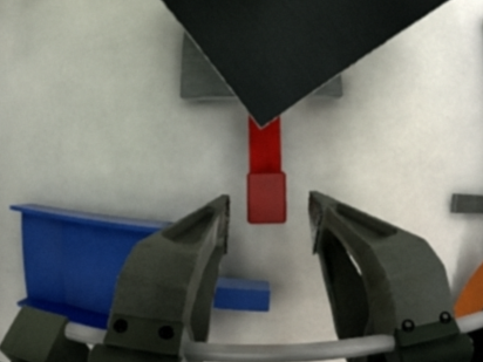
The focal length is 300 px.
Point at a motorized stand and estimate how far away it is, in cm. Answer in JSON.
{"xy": [267, 205], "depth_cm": 13.3}
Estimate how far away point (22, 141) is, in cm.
19.4
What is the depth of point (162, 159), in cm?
19.2
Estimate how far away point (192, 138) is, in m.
0.193
